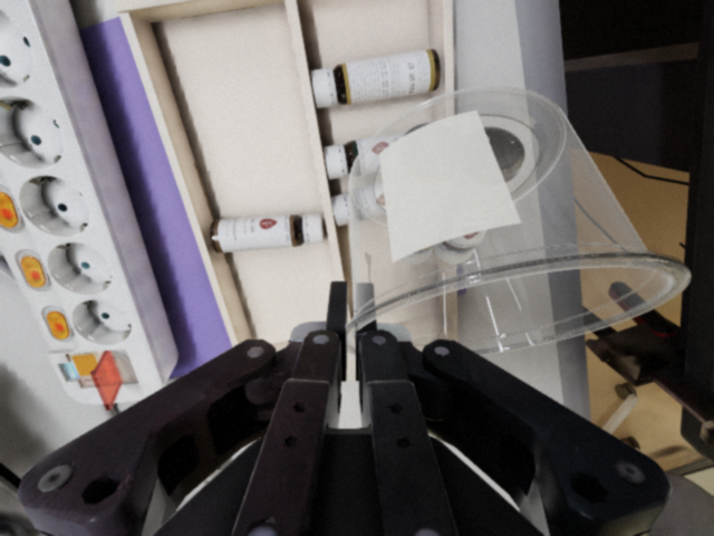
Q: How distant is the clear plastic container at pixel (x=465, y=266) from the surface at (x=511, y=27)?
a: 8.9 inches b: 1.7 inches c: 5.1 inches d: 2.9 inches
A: a: 8.9 inches
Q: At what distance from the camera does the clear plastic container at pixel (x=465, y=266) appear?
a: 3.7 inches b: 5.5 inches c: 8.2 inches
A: a: 3.7 inches
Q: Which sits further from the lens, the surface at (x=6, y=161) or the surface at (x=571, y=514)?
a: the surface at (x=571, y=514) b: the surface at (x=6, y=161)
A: b: the surface at (x=6, y=161)
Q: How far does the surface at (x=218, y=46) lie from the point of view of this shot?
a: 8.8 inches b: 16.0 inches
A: a: 8.8 inches
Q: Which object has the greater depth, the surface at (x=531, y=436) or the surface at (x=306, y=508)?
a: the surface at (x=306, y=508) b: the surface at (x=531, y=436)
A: b: the surface at (x=531, y=436)
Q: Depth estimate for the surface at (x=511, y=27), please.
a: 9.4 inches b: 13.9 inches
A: a: 9.4 inches
